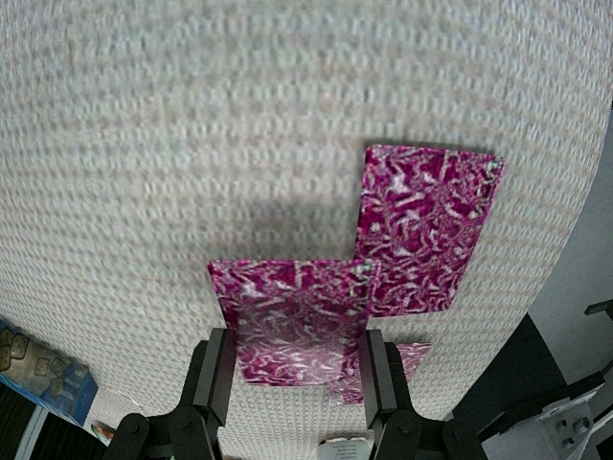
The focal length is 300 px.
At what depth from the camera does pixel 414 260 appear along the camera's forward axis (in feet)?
0.408

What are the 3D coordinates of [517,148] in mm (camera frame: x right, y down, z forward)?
(86, -33, 97)

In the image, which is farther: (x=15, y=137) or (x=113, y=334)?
(x=113, y=334)

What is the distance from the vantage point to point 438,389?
0.672ft

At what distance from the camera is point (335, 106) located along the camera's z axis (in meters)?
0.092

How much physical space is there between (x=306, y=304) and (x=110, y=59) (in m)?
0.117

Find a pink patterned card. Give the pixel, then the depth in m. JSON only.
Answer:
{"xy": [418, 229], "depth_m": 0.115}

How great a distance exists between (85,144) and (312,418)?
26.2 centimetres

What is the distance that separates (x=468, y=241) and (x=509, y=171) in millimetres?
36

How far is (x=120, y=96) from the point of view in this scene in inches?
3.42

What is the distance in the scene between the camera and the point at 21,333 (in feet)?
0.598

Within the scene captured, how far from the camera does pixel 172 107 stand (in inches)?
3.58

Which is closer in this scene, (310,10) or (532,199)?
(310,10)

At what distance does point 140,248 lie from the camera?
0.409 feet

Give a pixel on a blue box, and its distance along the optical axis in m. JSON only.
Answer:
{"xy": [17, 366], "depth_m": 0.158}

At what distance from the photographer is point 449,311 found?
0.487 feet

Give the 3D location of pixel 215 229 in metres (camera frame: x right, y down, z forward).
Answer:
(-0.038, 0.000, 0.119)

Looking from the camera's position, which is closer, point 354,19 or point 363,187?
point 354,19

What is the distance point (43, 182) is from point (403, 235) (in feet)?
0.562
